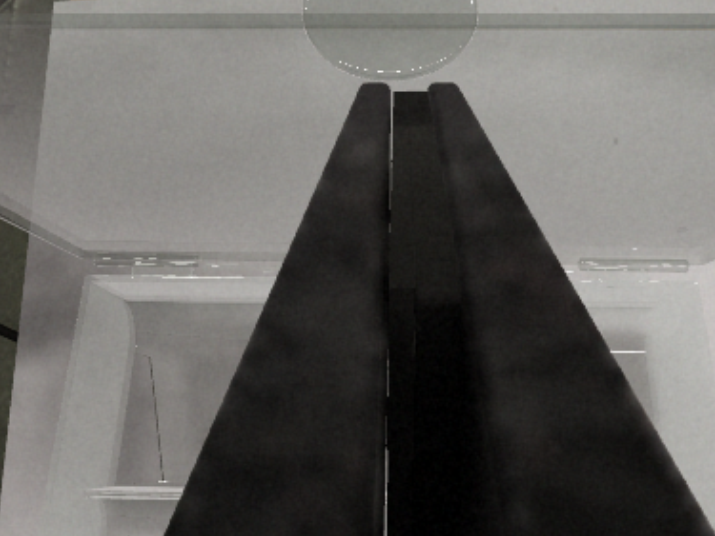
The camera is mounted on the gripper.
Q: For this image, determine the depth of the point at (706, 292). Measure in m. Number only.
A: 0.231
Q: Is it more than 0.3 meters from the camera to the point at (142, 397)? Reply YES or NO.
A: NO
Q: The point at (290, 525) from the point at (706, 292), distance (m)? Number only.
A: 0.242
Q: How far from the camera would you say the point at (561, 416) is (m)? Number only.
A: 0.030
